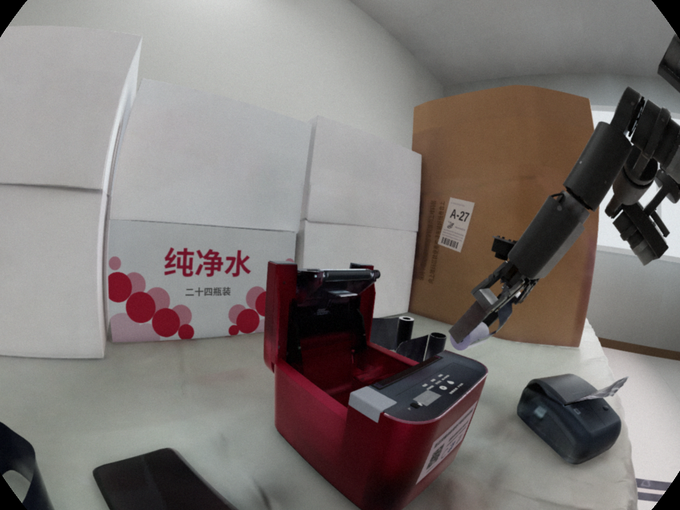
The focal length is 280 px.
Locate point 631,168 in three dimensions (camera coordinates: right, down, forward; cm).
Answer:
(37.2, -11.0, 20.1)

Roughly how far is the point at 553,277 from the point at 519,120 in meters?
0.372

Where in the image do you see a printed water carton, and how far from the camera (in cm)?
(208, 289), 41.9 cm

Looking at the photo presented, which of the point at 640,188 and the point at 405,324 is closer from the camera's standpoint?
the point at 640,188

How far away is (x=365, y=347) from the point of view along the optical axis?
27.9cm

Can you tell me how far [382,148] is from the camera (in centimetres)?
63.1

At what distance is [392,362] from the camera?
0.860ft

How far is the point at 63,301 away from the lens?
0.730 ft

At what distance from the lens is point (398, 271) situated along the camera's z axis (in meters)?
0.701

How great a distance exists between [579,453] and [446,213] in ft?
1.992

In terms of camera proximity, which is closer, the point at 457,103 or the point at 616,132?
the point at 616,132

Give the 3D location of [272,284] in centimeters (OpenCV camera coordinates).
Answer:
(-5.6, 2.5, 22.7)

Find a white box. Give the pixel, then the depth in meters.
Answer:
[244, 172], 0.436 meters

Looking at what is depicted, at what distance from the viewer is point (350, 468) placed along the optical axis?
14.8 centimetres

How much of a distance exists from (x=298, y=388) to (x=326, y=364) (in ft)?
0.232

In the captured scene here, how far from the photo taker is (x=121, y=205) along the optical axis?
12.18 inches

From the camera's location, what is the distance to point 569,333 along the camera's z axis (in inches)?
18.67

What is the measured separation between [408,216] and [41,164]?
746 mm

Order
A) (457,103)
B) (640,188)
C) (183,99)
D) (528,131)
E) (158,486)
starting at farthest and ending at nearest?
1. (457,103)
2. (528,131)
3. (183,99)
4. (640,188)
5. (158,486)
